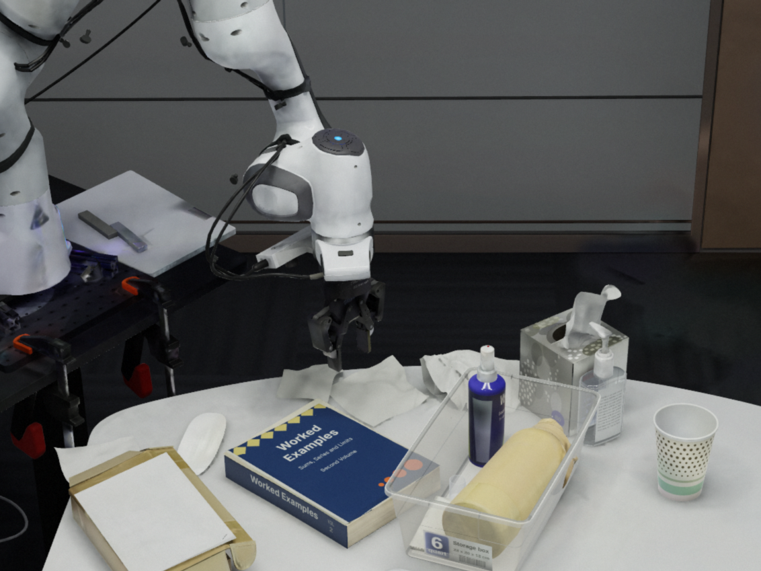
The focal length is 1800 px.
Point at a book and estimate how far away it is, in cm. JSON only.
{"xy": [305, 463], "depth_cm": 248.1}
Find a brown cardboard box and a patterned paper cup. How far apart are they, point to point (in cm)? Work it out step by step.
Brown cardboard box: at (214, 563), depth: about 228.0 cm
Patterned paper cup: at (679, 479), depth: about 243.7 cm
Offset in the image plane: about 62.5 cm
Depth offset = 243.7 - 228.0 = 15.7 cm
Distance = sqrt(offset in the image plane^2 + depth offset^2) = sqrt(62.5^2 + 15.7^2) = 64.4 cm
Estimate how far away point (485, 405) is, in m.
2.465
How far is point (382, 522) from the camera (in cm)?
242.3
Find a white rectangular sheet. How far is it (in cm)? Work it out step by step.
Location: (139, 529)
Opposite edges: (111, 547), (195, 487)
Size in pixels = sqrt((195 - 111)^2 + (547 - 487)^2) = 103 px
Physical size: about 14.2 cm
Depth = focal length * physical size / size in pixels = 1800 * 14.2 / 103 = 248.2 cm
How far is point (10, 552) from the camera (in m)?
3.565
